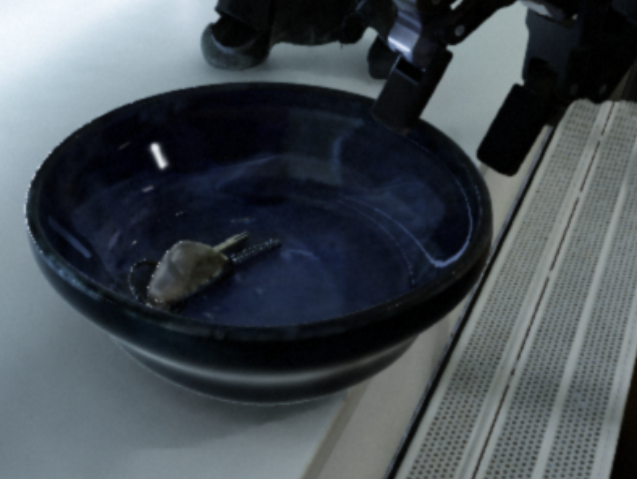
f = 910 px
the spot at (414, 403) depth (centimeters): 58.5
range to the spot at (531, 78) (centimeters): 41.4
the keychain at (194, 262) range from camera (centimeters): 39.5
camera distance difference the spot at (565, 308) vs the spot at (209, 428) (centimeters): 33.8
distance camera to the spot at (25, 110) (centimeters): 58.0
